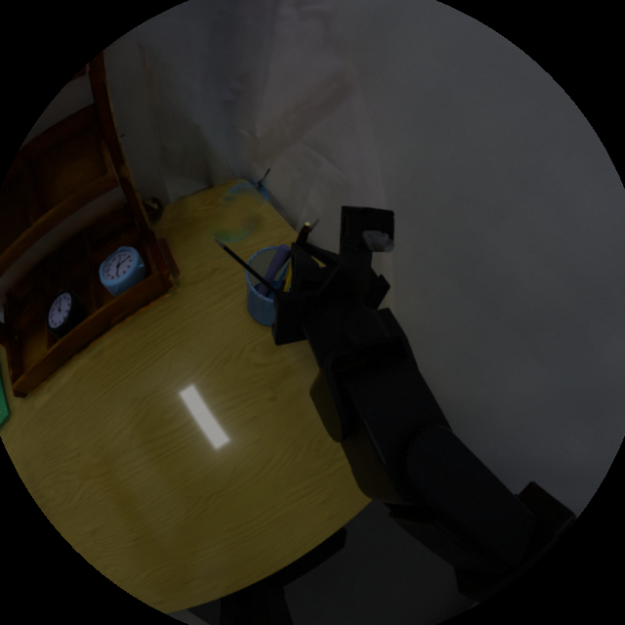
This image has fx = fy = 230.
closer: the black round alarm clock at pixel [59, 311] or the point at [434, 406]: point at [434, 406]
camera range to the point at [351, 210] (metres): 0.124
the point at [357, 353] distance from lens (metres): 0.154
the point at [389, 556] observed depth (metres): 0.745
